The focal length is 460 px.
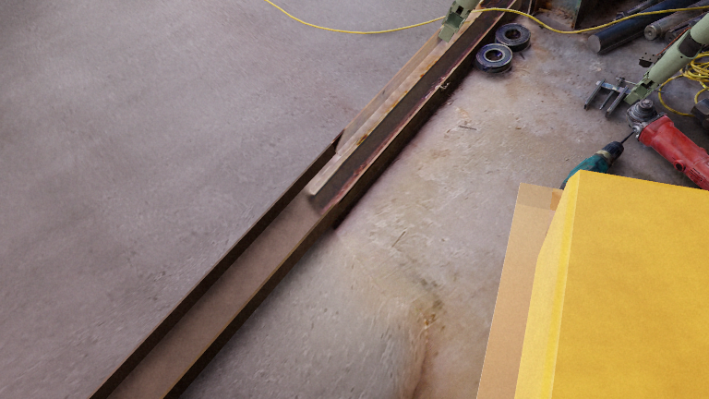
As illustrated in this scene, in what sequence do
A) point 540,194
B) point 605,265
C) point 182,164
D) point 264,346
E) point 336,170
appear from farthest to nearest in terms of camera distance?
point 182,164 → point 336,170 → point 264,346 → point 540,194 → point 605,265

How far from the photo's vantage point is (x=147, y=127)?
55.38 inches

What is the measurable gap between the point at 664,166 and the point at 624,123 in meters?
0.146

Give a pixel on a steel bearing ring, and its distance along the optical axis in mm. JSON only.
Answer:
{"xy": [485, 52], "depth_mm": 1308}

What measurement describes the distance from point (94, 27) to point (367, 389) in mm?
1701

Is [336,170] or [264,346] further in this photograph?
[336,170]

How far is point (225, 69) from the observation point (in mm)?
1498

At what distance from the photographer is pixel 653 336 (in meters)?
0.380

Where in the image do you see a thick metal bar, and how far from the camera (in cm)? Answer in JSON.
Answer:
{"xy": [594, 40], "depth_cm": 124.6}

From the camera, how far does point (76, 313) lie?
3.577ft

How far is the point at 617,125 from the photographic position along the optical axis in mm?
1130

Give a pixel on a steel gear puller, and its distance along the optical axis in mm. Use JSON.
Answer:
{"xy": [620, 80], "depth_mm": 1184}

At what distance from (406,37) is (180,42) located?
79.9 centimetres

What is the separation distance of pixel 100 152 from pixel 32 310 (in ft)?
1.603

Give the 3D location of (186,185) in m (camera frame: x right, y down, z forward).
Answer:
(-0.456, -0.039, 1.253)

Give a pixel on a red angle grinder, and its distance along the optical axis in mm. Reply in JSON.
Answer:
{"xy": [677, 148], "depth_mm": 1003}

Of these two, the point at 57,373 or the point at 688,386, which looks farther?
the point at 57,373

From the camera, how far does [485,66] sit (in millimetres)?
1282

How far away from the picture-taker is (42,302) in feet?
3.683

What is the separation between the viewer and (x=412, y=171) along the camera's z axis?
1154 millimetres

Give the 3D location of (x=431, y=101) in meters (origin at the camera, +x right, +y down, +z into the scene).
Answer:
(0.207, -0.264, 1.235)
